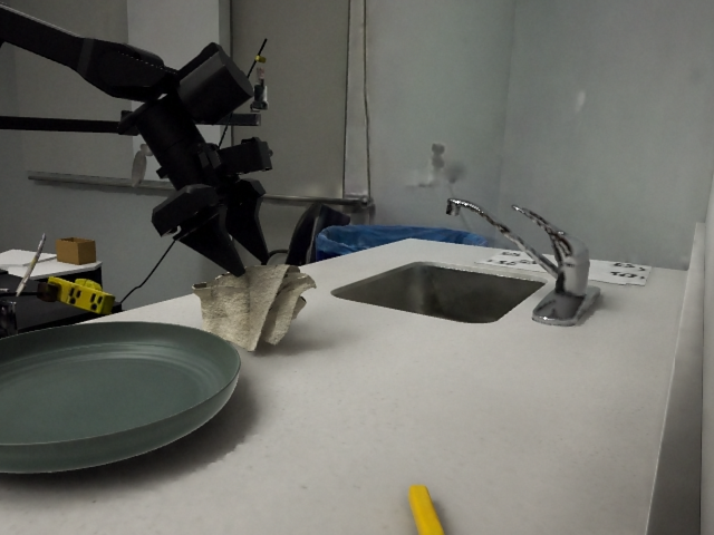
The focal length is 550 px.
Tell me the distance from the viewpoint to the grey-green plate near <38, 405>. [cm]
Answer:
44.5 cm
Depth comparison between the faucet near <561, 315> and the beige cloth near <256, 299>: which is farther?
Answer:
The faucet
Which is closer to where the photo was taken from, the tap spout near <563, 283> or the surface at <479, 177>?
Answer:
The tap spout near <563, 283>
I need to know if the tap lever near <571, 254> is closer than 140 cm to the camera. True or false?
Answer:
True
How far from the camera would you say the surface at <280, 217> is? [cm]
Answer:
243.6 cm
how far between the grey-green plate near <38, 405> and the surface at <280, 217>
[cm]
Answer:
202.0 cm
